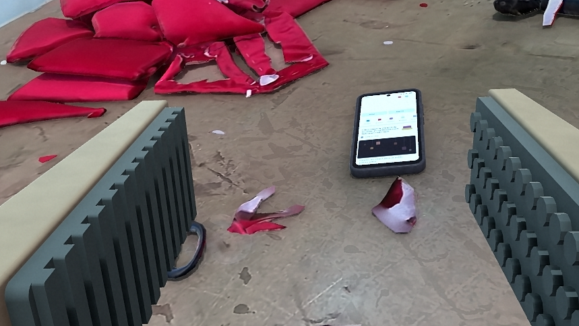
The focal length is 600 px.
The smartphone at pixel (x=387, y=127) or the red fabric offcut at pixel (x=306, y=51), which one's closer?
In the comparison between the red fabric offcut at pixel (x=306, y=51) and the smartphone at pixel (x=387, y=127), the closer to the camera is the smartphone.
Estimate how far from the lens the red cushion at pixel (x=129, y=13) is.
Seen from the camera, the red cushion at pixel (x=129, y=13) lies at a depth of 42.5 inches.
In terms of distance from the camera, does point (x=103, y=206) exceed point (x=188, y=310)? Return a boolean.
false
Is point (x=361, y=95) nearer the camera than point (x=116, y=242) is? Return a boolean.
false
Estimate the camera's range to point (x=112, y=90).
Relative to the camera, point (x=112, y=90) sits at a depth of 37.5 inches.
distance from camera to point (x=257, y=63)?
The distance between the camera and point (x=257, y=63) comes out to 36.8 inches.
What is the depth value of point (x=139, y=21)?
In this image, the depth of point (x=139, y=21) is roughly 41.3 inches.
